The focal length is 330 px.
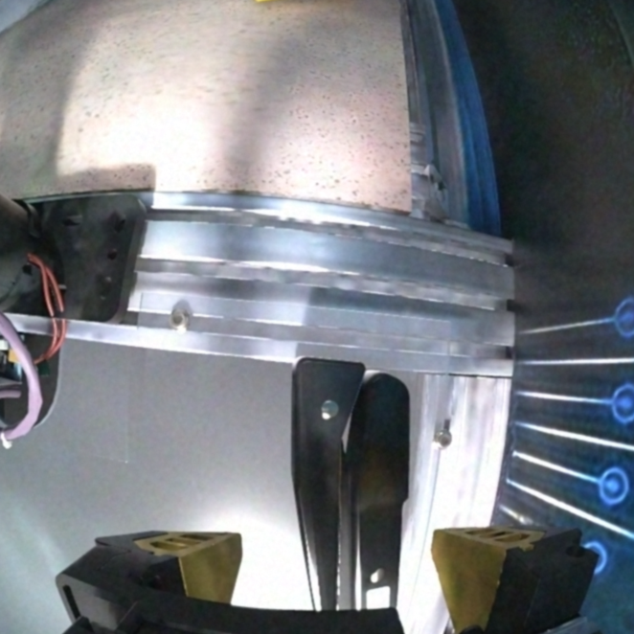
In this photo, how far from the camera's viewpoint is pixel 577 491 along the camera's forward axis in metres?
0.11

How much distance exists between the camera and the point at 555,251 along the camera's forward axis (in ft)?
0.49

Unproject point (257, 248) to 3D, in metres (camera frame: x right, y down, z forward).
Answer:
(-0.032, -0.036, 0.173)

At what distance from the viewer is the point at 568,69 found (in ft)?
0.39

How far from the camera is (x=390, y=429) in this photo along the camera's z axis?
0.14 m

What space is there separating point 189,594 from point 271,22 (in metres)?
0.34

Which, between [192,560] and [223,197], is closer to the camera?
[192,560]

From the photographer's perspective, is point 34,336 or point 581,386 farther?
point 34,336

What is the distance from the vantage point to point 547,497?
0.417ft

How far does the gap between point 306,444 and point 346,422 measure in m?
0.02

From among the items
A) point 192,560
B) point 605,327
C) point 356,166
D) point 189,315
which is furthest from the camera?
point 356,166

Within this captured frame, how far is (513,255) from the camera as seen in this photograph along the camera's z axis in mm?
190

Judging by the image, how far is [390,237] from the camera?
19.1 centimetres

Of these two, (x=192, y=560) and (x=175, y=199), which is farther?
(x=175, y=199)

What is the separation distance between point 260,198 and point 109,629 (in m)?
0.19

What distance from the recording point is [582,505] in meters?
0.10

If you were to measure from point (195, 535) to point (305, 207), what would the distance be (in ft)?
0.55

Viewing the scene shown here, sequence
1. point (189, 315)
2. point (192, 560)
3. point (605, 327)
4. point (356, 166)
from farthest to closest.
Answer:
point (356, 166) > point (189, 315) > point (605, 327) > point (192, 560)

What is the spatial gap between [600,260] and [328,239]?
0.14m

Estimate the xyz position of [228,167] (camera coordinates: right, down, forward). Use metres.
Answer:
(-0.052, -0.088, 0.177)

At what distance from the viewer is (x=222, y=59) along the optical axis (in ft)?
0.62

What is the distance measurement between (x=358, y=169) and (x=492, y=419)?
17.7 centimetres

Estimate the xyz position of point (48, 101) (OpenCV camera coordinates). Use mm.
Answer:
(-222, -182, 171)
